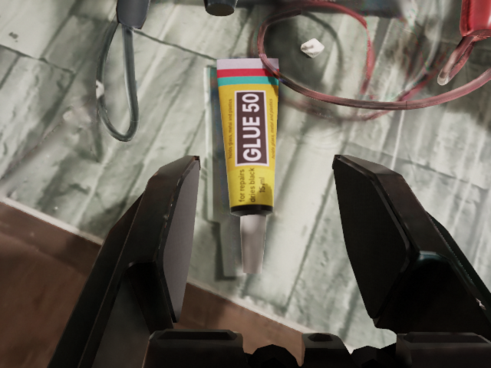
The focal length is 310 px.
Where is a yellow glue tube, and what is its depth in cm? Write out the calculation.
Location: (247, 172)
Opposite edges: (223, 138), (276, 136)
Apparent span = √((276 - 223)² + (138 - 136)²) = 53 px
Actual span ≈ 2.5 cm
Distance = focal length · actual span / apparent span = 310 · 2.5 / 53 = 14.6 cm
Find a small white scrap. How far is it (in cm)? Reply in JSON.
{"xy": [312, 50], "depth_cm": 16.5}
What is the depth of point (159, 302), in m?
0.067
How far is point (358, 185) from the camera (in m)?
0.085
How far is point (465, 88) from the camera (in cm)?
11.1
